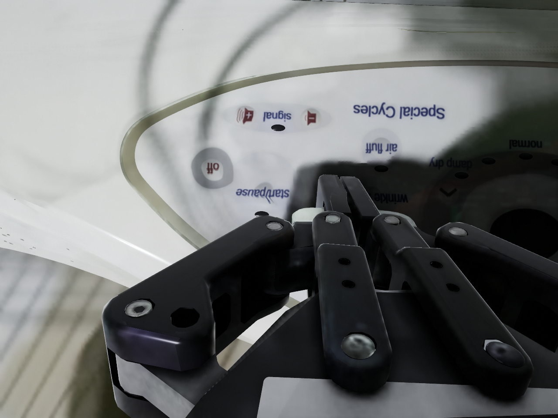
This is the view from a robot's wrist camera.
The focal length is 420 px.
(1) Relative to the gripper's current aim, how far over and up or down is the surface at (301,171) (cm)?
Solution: Shift 1.3 cm left and 0.5 cm up.
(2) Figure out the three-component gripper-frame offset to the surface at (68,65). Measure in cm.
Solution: Approximately 11.6 cm left, 4.8 cm up and 4.2 cm forward.
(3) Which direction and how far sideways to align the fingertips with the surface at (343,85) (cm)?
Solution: It's 0.7 cm right.
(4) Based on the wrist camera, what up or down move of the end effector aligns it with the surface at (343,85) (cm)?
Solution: 3.9 cm up in the wrist view.
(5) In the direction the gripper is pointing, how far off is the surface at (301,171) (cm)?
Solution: 1.8 cm along the approach axis.
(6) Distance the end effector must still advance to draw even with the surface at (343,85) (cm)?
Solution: That'd be 3.7 cm.
